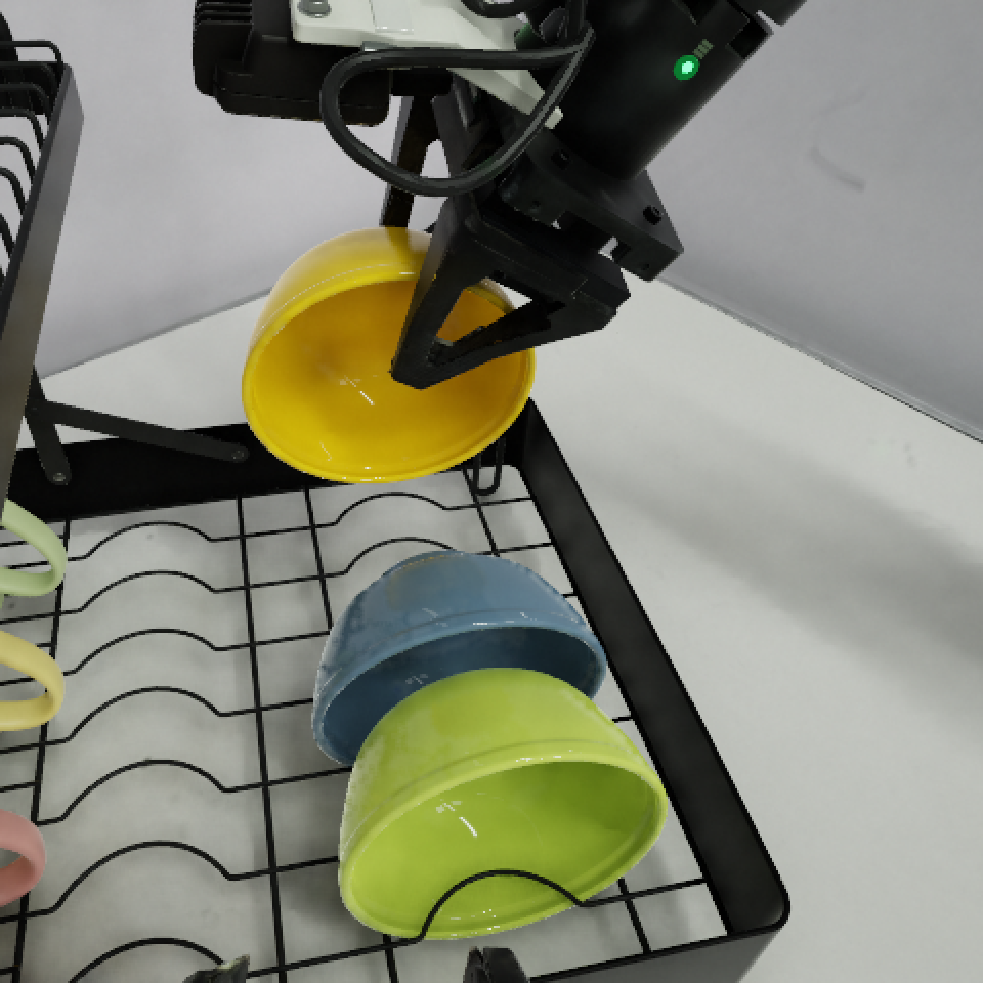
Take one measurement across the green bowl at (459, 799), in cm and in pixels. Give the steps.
Actual span ≈ 9.6 cm
Opposite edges: (342, 825), (644, 760)
Span in pixels = sqrt((644 - 342)^2 + (825 - 760)^2) = 309 px
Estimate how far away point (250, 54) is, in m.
0.231
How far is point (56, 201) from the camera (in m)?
0.242
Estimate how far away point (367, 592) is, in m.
0.322
